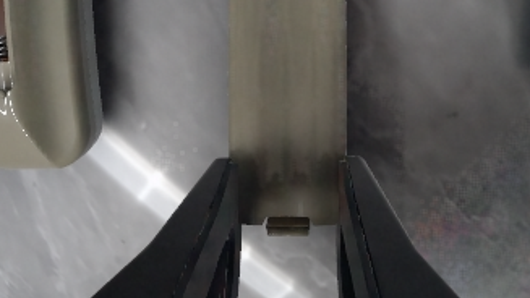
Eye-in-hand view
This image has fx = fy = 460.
how far r the fingers from the beige remote control at pixel (x=7, y=72)
Measure in m. Just the number.
Answer:
0.068
